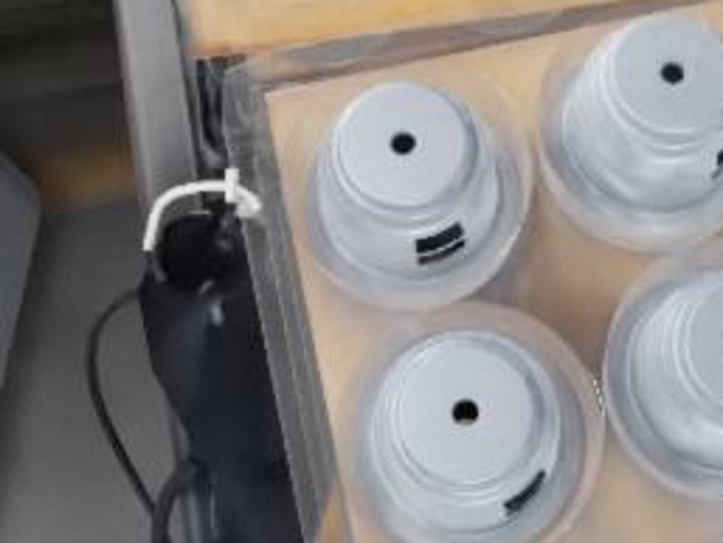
Input: Who's farther from the camera here, the stepped grey cup @ 420,389 or the black pouch @ 218,344?
Output: the black pouch
Input: need distance the stepped grey cup @ 420,389 to the surface at 687,212
Output: 15.2 centimeters
Input: i need the depth for the surface at 400,364
Output: 52.2 centimeters
Input: What's the camera's distance to the surface at 687,212?
Output: 57.4 centimeters
